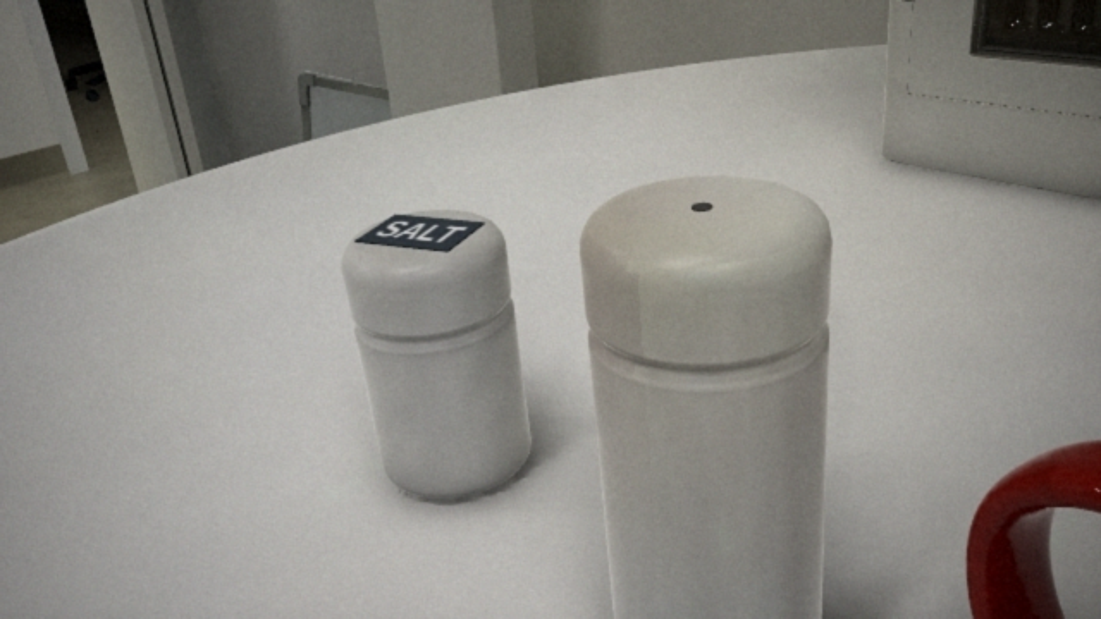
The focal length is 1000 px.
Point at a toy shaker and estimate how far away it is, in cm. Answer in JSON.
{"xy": [738, 363], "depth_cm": 13.7}
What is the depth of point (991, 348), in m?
0.270
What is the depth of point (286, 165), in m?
0.485
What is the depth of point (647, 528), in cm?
15.5
